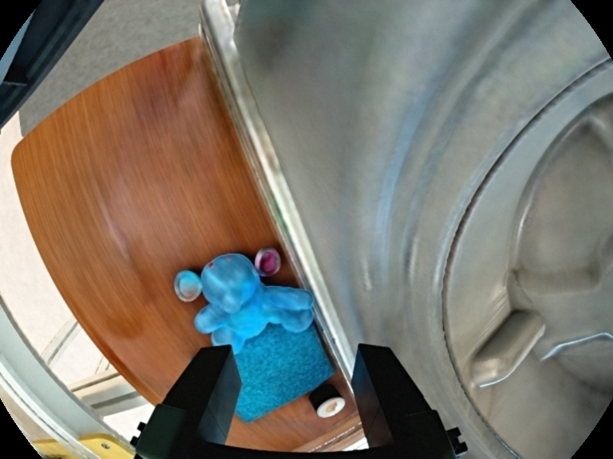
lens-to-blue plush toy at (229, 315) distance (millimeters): 142
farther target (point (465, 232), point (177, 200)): point (177, 200)
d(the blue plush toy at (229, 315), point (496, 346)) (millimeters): 176
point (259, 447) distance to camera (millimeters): 203
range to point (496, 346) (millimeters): 108
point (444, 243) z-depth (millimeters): 84
